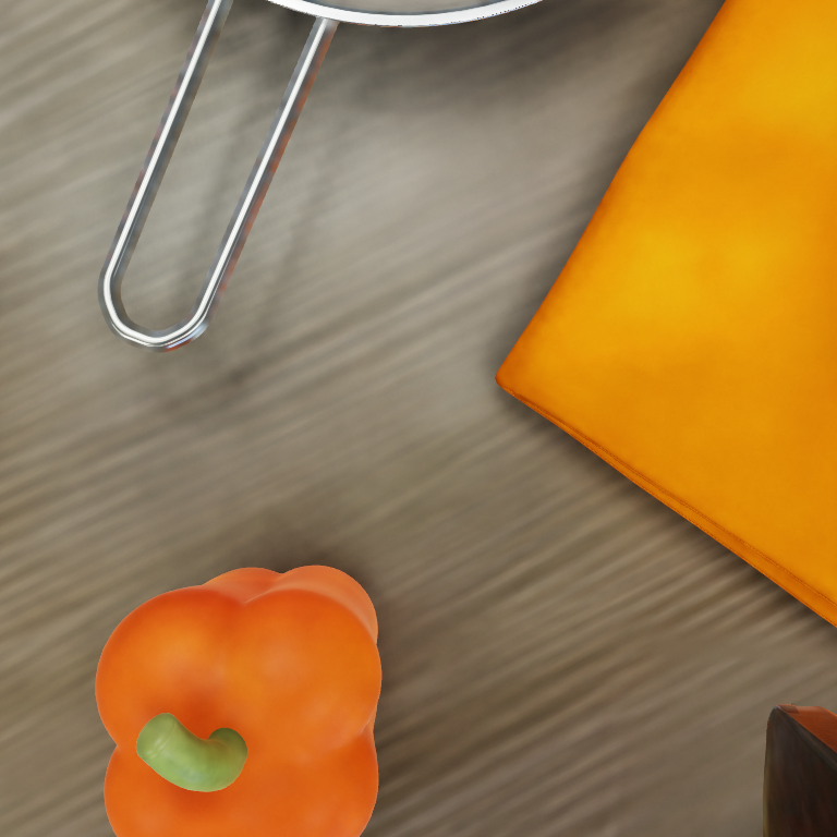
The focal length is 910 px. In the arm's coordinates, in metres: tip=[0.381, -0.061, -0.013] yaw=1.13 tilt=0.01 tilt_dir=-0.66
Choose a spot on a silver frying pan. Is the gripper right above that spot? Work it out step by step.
Silver frying pan: pixel (246, 216)
Going straight down, the gripper lands at: (396, 622)
Offset right in the image ≈ -0.027 m
Offset up in the image ≈ 0.081 m
Image right, in the arm's axes = (cos(yaw), sin(yaw)) = (cos(1.13), sin(1.13)) = (0.427, 0.904)
Image up, in the arm's axes = (-sin(yaw), cos(yaw)) = (-0.904, 0.427)
Move = offset right × image right + offset up × image up = -0.027 × (0.427, 0.904) + 0.081 × (-0.904, 0.427) = (-0.085, 0.010) m
Target = tip + move = (0.381, -0.061) + (-0.085, 0.010) = (0.296, -0.051) m
Length of the move = √((-0.085)² + 0.010²) = 0.086 m
Lined up (within 0.02 m)? 0.086 ≥ 0.02, so no
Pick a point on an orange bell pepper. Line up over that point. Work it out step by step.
Orange bell pepper: pixel (219, 737)
Going straight down, the gripper lands at: (396, 622)
Offset right in the image ≈ -0.024 m
Offset up in the image ≈ -0.003 m
Image right, in the arm's axes = (cos(yaw), sin(yaw)) = (cos(1.13), sin(1.13)) = (0.427, 0.904)
Image up, in the arm's axes = (-sin(yaw), cos(yaw)) = (-0.904, 0.427)
Move = offset right × image right + offset up × image up = -0.024 × (0.427, 0.904) + (-0.003) × (-0.904, 0.427) = (-0.008, -0.023) m
Target = tip + move = (0.381, -0.061) + (-0.008, -0.023) = (0.373, -0.084) m
Length of the move = √((-0.008)² + (-0.023)²) = 0.024 m
Lined up already (within 0.02 m)? 0.024 ≥ 0.02, so no
